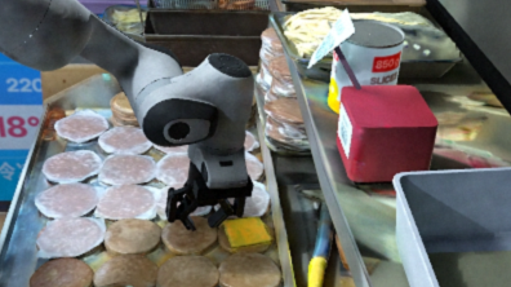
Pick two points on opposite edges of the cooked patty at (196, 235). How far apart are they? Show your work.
Actual size ≈ 9.7 cm
Edge pixels: (161, 235), (218, 235)
Size in the image = 218 - 161 = 57 px
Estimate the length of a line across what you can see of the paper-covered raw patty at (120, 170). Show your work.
Actual size ≈ 11.2 cm
Edge pixels: (100, 170), (158, 170)
Size in the image = 158 - 100 = 58 px
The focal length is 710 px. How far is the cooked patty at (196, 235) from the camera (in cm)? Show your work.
Depth = focal length · actual size / size in the image = 710 · 9.7 / 57 = 120.8 cm
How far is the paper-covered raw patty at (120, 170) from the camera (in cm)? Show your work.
Depth = focal length · actual size / size in the image = 710 · 11.2 / 58 = 137.1 cm
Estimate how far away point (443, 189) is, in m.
0.79
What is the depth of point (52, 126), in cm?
153.3
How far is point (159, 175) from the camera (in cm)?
138.2
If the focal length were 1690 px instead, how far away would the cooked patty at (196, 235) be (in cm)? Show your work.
Depth = focal length · actual size / size in the image = 1690 · 9.7 / 57 = 287.6 cm
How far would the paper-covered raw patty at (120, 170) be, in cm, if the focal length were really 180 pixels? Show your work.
Depth = focal length · actual size / size in the image = 180 · 11.2 / 58 = 34.8 cm
